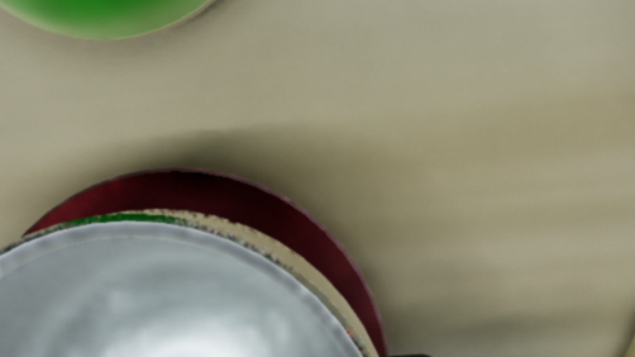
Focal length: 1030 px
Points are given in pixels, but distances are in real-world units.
How far is the spot at pixel (76, 284) located from the spot at pixel (75, 34)? Round it.
0.05 meters
Does the spot at pixel (86, 288) fall at a range of less than 0.4 meters from the camera?
yes
depth of the spot at pixel (51, 351)
Round it.
0.19 meters
